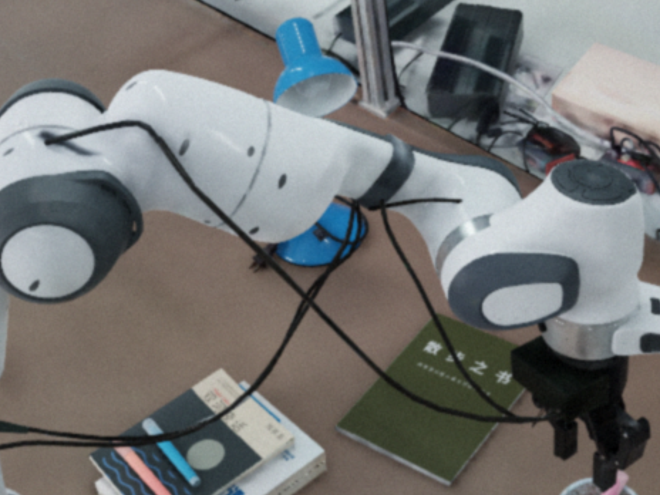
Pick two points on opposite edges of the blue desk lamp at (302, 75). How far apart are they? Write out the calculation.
Real span ≈ 11.8 cm
Endpoints: (277, 44), (332, 112)
Span in the image = √((332 - 277)² + (112 - 44)²) = 87 px
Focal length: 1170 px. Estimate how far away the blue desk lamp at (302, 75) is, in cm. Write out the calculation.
Depth = focal length · real span / span in the image = 1170 · 11.8 / 87 = 158.7 cm
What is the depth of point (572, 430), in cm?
120.9
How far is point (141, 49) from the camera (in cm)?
233.8
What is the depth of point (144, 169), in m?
0.884
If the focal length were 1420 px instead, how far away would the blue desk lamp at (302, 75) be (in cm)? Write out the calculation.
Depth = focal length · real span / span in the image = 1420 · 11.8 / 87 = 192.6 cm
